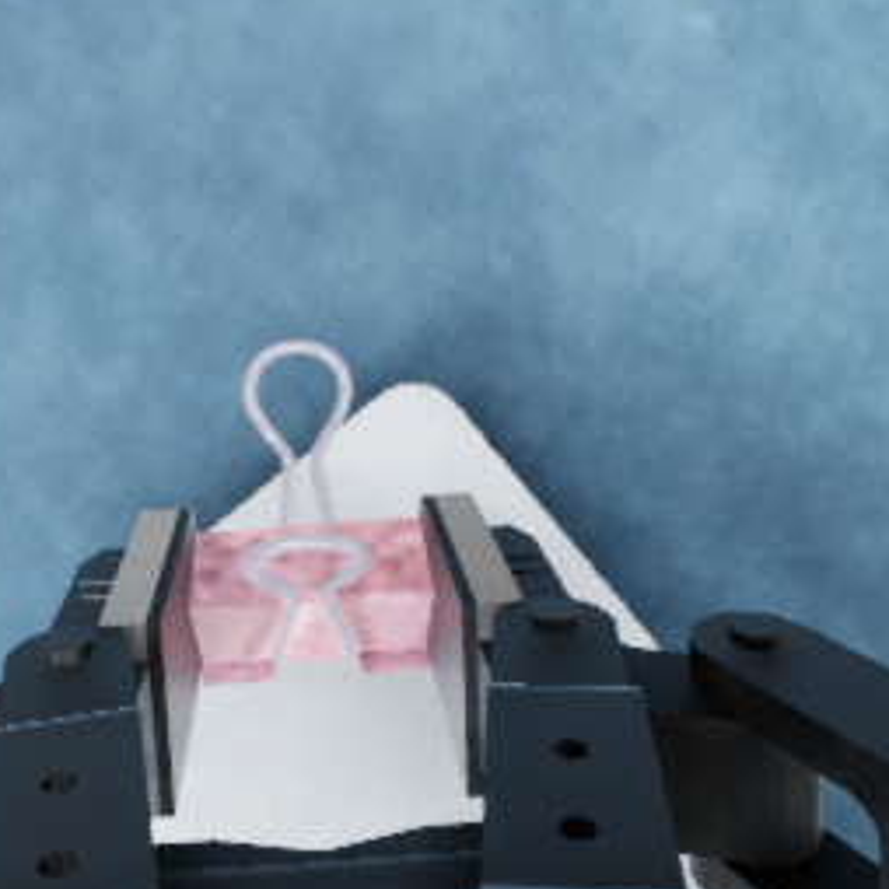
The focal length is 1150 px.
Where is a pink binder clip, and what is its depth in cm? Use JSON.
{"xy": [313, 596], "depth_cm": 14.4}
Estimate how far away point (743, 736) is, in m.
0.103
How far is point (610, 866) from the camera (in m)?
0.070
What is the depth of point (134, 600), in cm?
12.4
